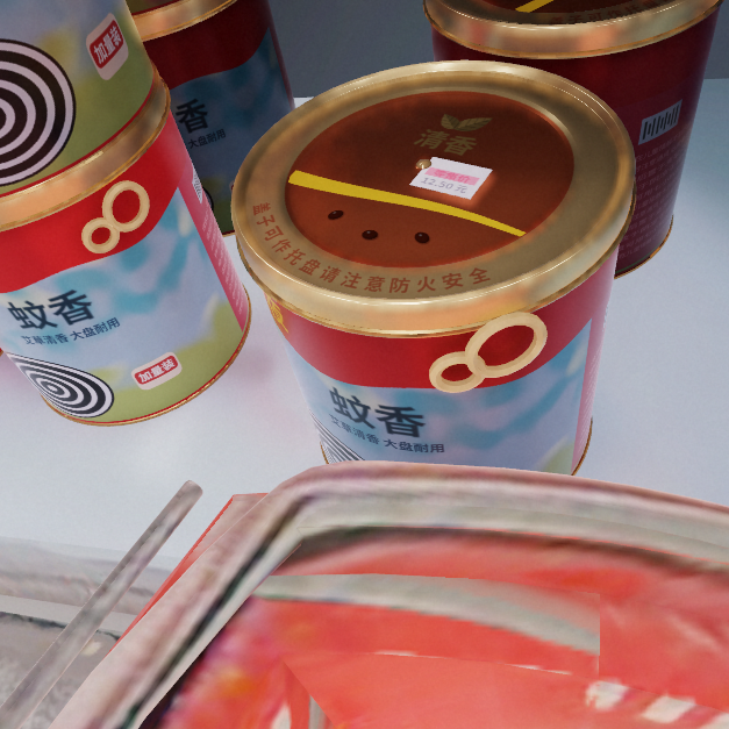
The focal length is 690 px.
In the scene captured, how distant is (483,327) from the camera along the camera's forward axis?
0.194 m

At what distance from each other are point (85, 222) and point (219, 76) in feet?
0.498

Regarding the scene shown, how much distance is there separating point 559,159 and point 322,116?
3.64 inches

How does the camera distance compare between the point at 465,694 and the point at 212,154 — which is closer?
the point at 465,694

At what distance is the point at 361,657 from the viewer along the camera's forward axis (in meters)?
0.181

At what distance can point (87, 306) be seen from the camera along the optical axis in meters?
0.306

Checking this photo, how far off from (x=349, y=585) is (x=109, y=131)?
0.650 feet

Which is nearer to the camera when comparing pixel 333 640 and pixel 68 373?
pixel 333 640

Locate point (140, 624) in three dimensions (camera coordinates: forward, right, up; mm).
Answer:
(162, -53, -62)

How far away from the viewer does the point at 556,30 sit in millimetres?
274

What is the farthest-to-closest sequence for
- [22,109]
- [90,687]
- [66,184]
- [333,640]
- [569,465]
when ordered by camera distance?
[569,465] > [66,184] > [22,109] > [333,640] > [90,687]

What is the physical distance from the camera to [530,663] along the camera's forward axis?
0.172m

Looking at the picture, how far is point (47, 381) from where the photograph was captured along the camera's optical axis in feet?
1.144

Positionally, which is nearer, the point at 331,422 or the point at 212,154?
the point at 331,422

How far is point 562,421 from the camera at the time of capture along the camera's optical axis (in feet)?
0.851

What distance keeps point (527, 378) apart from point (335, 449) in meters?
0.096

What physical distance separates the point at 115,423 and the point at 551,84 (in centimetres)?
26.9

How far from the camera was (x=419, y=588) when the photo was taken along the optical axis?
0.606 feet

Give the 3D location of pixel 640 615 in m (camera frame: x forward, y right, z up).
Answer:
(0.172, 0.069, -0.063)

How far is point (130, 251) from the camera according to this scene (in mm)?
302

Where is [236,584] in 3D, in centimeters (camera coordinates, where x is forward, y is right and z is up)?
(16.8, -3.1, -5.4)

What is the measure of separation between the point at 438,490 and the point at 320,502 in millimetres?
31

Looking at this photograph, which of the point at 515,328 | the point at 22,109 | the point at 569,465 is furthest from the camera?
the point at 569,465
